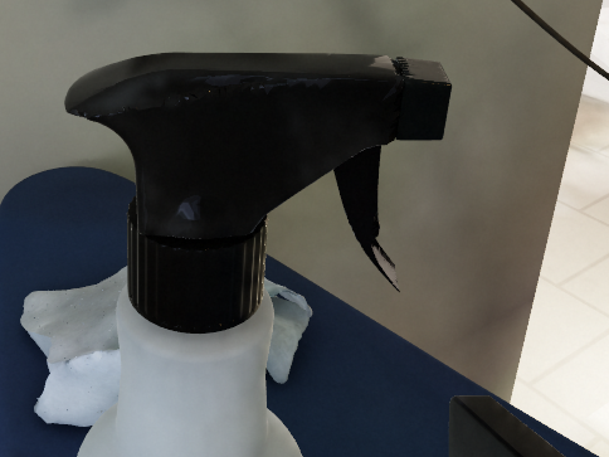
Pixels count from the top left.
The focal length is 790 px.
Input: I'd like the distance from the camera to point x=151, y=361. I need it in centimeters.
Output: approximately 18.3 cm
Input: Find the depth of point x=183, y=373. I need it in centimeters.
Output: approximately 18.3 cm
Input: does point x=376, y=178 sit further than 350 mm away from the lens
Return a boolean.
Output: false
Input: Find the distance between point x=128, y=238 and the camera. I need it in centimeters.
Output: approximately 17.8 cm
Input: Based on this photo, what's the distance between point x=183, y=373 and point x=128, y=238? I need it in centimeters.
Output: approximately 3.4 cm
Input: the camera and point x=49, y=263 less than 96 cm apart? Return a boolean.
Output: true
